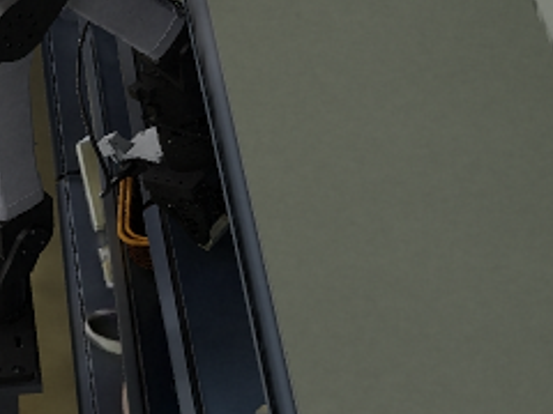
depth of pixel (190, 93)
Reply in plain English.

From the look of it, pixel (190, 93) is 2.02m from the camera.

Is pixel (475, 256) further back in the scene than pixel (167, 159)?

No.

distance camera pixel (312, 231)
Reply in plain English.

The distance from the camera to pixel (312, 231) is 1.57m.

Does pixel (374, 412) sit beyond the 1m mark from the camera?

Yes.

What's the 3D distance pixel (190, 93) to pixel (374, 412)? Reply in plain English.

In the real scene, pixel (190, 93) and pixel (374, 412) are separated by 0.66m, point to point.

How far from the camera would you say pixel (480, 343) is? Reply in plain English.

From the viewpoint of this photo, pixel (480, 343) is 1.49m away.

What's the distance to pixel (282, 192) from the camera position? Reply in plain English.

In this image, the depth of pixel (282, 192) is roughly 1.60m.

